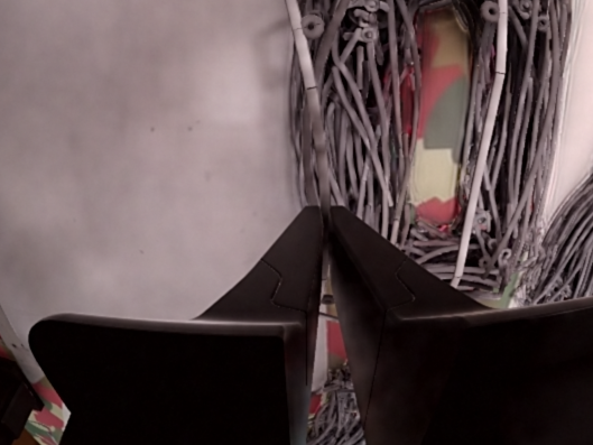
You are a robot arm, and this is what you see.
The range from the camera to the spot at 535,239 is 158 mm.
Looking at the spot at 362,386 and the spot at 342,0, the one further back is the spot at 342,0.
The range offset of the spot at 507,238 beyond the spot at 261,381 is 103 mm.
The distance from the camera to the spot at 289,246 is 81 mm.
